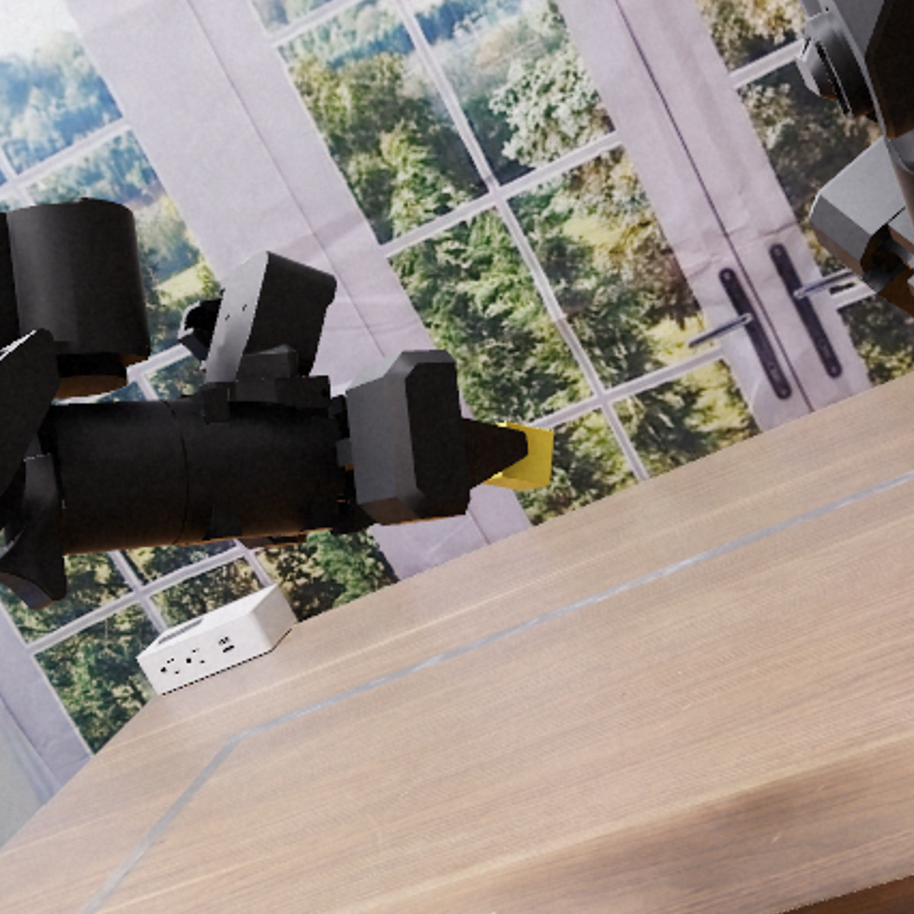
Okay, and how long is the white box, in cm? Round it. Don't use digits. Sixteen centimetres.
How far is the white box from me, looking through this camera, in cm? Round it. Don't use digits. One hundred forty-three centimetres.
Camera-to-yellow block range, in cm? Round it. Don't use digits. Sixty-six centimetres.
Checking: how far is the yellow block seen at (518, 479) from the white box seen at (249, 631), in cm? Round it. Don't use digits. Eighty-three centimetres.
